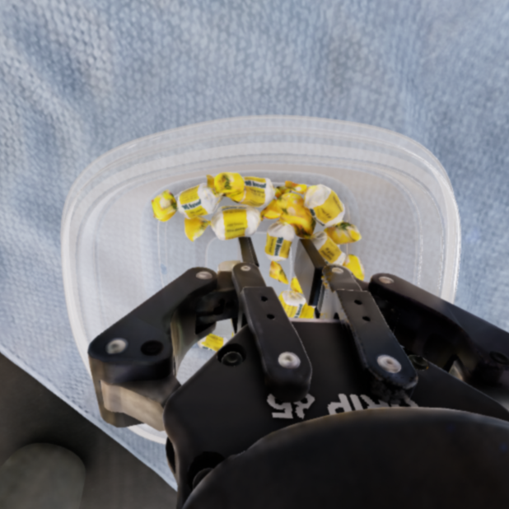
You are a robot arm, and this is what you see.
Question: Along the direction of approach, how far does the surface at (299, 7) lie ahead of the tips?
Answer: Close to 0.8 centimeters.

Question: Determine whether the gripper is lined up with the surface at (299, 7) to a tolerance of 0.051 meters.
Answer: No

